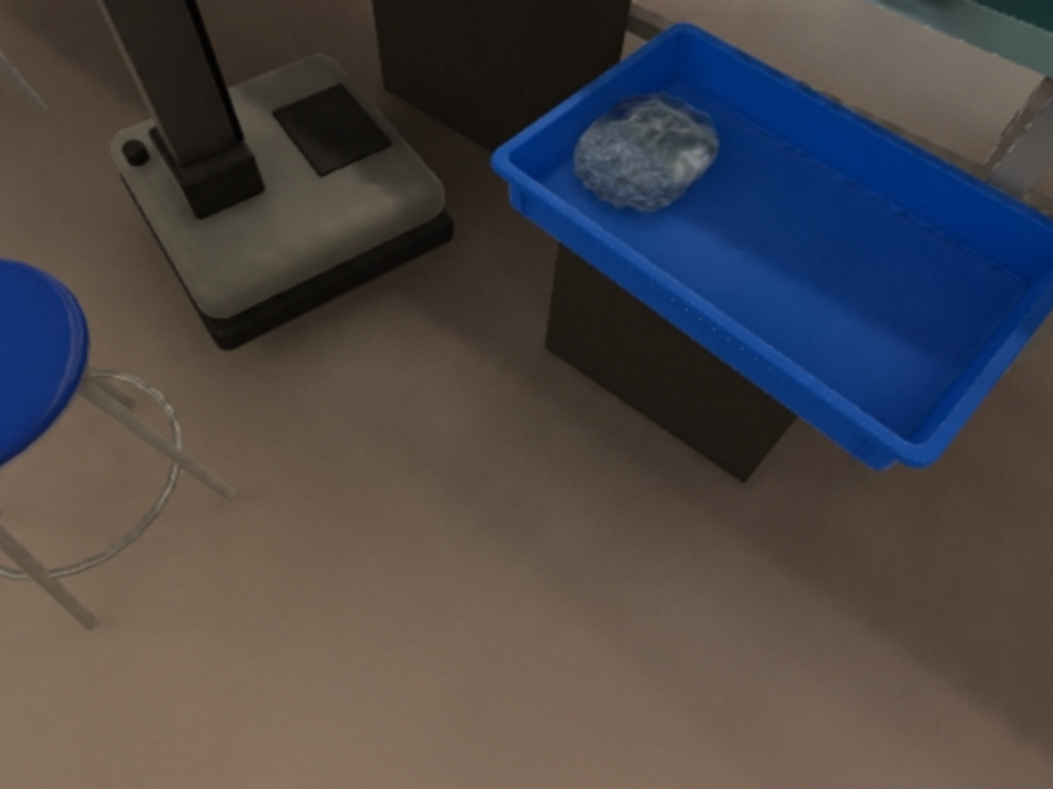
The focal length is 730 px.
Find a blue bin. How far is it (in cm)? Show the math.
Location: (840, 248)
Endpoints: (599, 77), (1003, 372)
Span in the image = √((1003 − 599)² + (372 − 77)²) = 500 px
Real span ≈ 57.9 cm
Distance from the camera = focal length × real span ÷ span in the image = 730 × 57.9 ÷ 500 = 84.5 cm
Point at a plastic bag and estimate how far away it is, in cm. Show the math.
Location: (639, 153)
Endpoints: (610, 111), (683, 191)
Span in the image = √((683 − 610)² + (191 − 111)²) = 108 px
Real span ≈ 14.6 cm
Distance from the camera = focal length × real span ÷ span in the image = 730 × 14.6 ÷ 108 = 98.7 cm
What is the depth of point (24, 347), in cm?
81.4
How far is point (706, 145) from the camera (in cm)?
91.7
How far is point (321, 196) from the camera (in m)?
1.256
